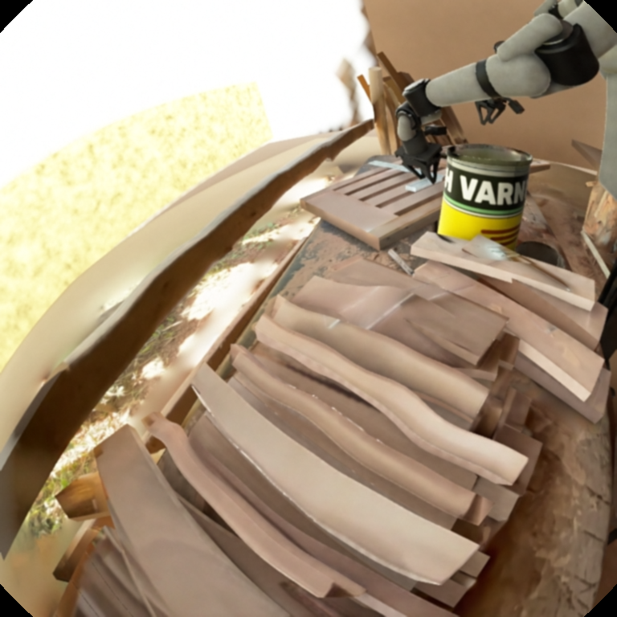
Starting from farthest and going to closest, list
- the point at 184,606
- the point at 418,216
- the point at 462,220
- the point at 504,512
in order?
the point at 418,216, the point at 462,220, the point at 504,512, the point at 184,606

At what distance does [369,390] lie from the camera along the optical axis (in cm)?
25.7

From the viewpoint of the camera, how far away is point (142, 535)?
0.636ft

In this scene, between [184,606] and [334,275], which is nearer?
[184,606]

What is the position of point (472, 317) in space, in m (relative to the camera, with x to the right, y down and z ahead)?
(0.197, 0.011, 0.302)

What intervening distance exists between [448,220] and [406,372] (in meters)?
0.312

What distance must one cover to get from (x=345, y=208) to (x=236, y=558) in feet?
2.283

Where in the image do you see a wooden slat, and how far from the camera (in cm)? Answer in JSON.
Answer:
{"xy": [450, 493], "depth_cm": 17.1}

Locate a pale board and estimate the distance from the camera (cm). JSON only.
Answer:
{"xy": [432, 244], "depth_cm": 42.0}

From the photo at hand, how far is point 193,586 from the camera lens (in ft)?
0.500

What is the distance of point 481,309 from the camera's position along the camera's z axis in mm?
309

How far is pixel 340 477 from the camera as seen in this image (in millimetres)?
195

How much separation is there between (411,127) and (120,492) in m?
0.754

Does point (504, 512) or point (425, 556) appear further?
point (504, 512)

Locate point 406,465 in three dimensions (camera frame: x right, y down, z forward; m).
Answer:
(0.080, 0.128, 0.198)

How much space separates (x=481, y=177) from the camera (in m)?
0.346

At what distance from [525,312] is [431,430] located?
22.5cm

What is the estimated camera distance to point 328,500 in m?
0.190

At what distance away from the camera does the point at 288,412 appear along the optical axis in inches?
12.09
